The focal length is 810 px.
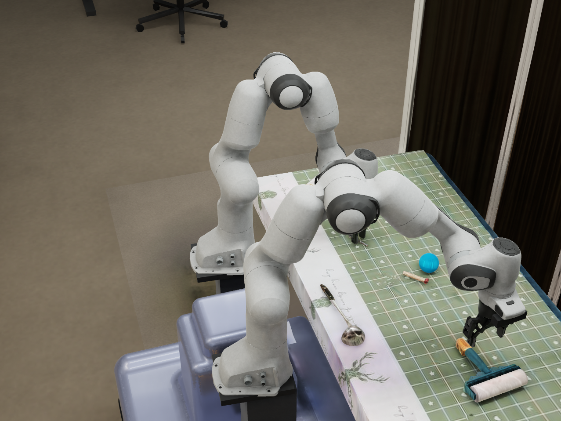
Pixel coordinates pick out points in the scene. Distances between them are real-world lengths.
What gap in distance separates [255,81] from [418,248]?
829 millimetres

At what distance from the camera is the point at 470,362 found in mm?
2309

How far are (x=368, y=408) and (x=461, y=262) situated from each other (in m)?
0.484

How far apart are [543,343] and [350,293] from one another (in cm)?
58.8

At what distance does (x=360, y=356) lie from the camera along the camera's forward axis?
2326 millimetres

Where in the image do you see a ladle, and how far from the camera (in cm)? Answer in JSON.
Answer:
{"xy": [352, 332], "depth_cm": 236.4}

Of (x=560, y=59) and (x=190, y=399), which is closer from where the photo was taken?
(x=190, y=399)

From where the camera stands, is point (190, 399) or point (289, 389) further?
point (190, 399)

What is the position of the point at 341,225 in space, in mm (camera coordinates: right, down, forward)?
(138, 34, 1833)

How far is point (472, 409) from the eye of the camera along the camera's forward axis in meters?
2.176

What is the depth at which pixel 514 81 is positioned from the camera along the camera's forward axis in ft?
10.321

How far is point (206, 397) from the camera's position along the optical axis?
2.430m

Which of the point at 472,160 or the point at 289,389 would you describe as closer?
the point at 289,389

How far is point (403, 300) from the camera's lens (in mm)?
2509

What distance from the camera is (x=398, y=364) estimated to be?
2303mm

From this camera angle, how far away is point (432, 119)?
3521mm

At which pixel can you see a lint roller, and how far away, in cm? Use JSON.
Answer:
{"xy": [479, 388], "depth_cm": 217.4}

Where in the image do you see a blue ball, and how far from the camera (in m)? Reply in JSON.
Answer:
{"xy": [429, 265], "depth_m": 2.573}

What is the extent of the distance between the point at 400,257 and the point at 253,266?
779 millimetres

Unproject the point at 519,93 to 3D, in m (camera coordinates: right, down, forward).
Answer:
(0.926, -0.455, 3.148)
